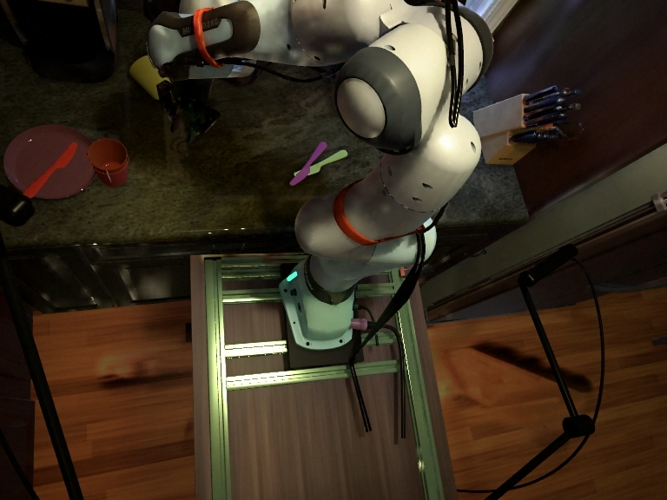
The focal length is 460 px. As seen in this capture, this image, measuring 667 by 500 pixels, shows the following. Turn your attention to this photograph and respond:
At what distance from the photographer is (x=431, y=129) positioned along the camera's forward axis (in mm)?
529

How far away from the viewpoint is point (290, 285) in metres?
1.078

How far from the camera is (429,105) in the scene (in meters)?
0.495

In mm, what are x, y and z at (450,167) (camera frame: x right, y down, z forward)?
(139, -98, 546)

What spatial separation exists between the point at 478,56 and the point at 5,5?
3.243 feet

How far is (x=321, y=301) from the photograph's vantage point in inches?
38.80

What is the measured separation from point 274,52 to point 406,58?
213 millimetres

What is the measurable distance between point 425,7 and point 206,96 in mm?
525

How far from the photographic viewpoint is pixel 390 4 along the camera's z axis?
0.514 metres

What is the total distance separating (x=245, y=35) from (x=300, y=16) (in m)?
0.087

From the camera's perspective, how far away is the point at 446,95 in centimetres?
50.8

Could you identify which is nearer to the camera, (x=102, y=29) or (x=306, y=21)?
(x=306, y=21)

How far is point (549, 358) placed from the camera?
39.55 inches

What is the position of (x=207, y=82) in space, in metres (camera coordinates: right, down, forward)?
(-0.244, -0.323, 0.890)

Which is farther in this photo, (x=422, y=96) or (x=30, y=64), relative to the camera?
(x=30, y=64)

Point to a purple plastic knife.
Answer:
[320, 147]

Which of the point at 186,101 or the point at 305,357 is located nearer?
the point at 186,101

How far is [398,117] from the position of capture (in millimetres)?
475

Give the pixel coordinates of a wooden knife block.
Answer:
[525,122]
